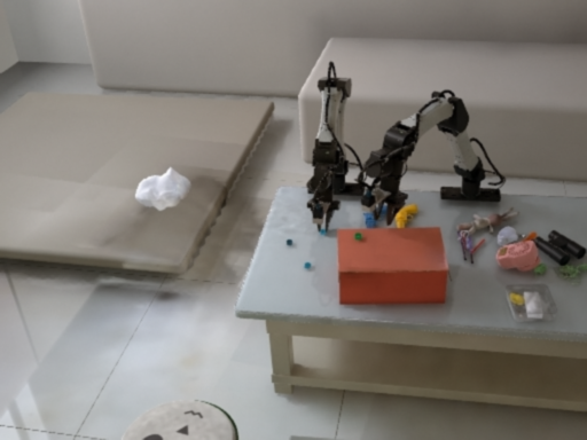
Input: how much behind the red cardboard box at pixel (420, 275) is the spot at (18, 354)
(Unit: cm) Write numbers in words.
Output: Fifty-eight centimetres
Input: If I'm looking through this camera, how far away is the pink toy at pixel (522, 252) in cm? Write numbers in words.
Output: Two hundred eleven centimetres
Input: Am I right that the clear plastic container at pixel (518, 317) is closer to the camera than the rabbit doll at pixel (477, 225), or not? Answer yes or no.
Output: Yes
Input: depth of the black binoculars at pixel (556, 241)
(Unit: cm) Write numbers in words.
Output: Two hundred twenty-two centimetres
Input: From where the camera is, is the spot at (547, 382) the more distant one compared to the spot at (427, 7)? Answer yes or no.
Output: No
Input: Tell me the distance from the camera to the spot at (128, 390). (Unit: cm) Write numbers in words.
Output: Two hundred forty-one centimetres
